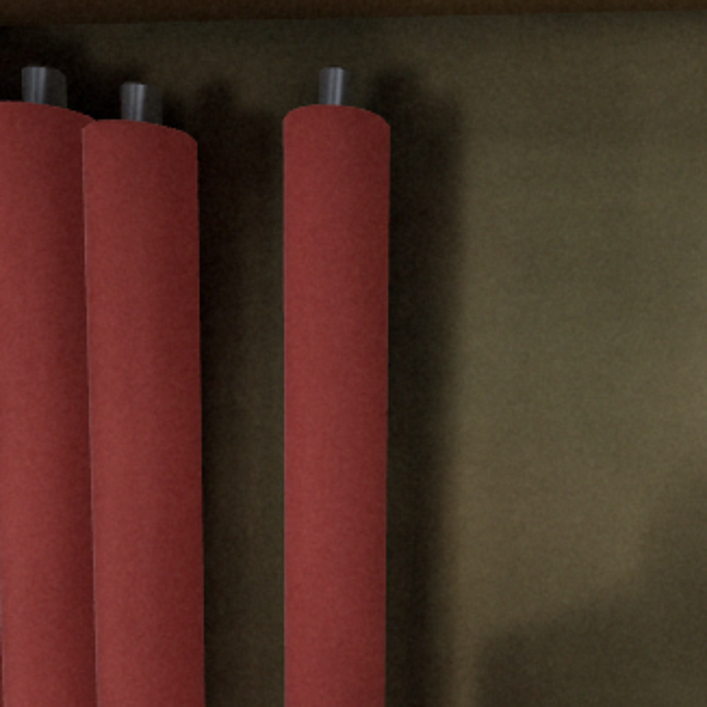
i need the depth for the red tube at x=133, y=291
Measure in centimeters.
8.6 cm
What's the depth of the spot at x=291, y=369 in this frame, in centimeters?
8.2 cm
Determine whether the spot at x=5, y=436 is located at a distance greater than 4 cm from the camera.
yes
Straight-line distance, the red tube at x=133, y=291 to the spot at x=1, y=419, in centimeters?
2.7 cm
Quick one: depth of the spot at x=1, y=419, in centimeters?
9.3 cm
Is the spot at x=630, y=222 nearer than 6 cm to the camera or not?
no
